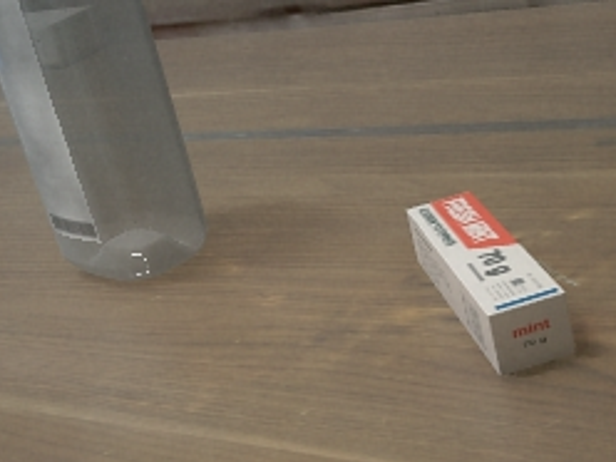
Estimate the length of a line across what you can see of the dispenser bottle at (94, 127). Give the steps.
Physical size ≈ 8.9 cm
Endpoints: (25, 151), (173, 101)
Size in pixels = √((173 − 25)² + (151 − 101)²) = 156 px
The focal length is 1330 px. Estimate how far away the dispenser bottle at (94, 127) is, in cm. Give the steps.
Distance from the camera = focal length × physical size / size in pixels = 1330 × 8.9 / 156 = 75.9 cm
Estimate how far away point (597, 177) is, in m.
0.73
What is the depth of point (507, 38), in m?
1.03
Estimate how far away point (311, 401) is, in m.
0.58
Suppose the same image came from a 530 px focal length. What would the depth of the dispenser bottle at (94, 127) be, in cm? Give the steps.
Distance from the camera = focal length × physical size / size in pixels = 530 × 8.9 / 156 = 30.2 cm
